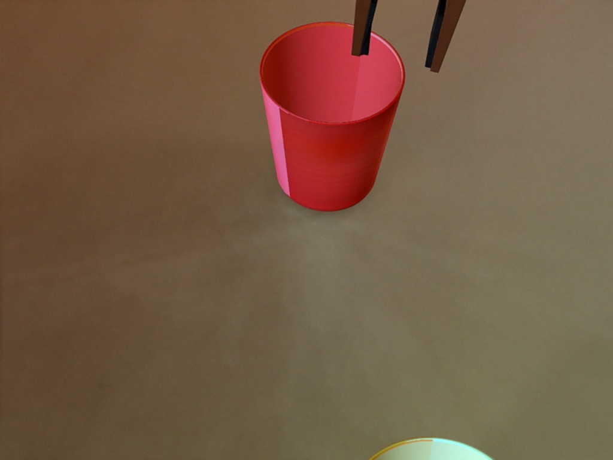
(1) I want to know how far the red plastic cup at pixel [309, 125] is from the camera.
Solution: 82.5 centimetres
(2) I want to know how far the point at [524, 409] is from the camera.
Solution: 81.5 centimetres
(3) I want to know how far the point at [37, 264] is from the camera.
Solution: 86.5 centimetres
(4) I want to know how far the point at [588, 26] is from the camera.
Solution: 99.7 centimetres
